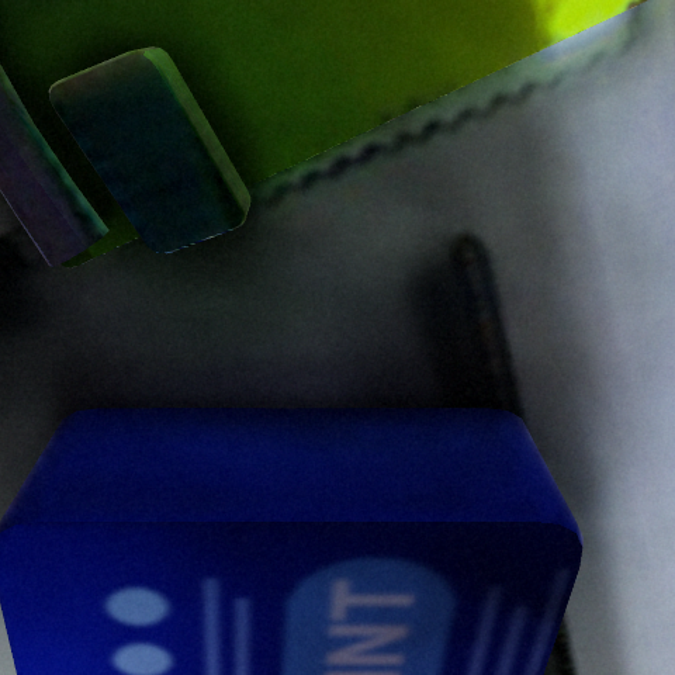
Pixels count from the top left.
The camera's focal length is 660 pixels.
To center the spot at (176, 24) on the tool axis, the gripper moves 0.009 m left and 0.067 m up.
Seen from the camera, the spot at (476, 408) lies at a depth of 0.095 m.
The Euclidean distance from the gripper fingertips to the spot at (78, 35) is 0.070 m.
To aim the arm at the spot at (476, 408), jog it 0.029 m right and 0.020 m up.
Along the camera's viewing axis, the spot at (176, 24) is 0.072 m out.
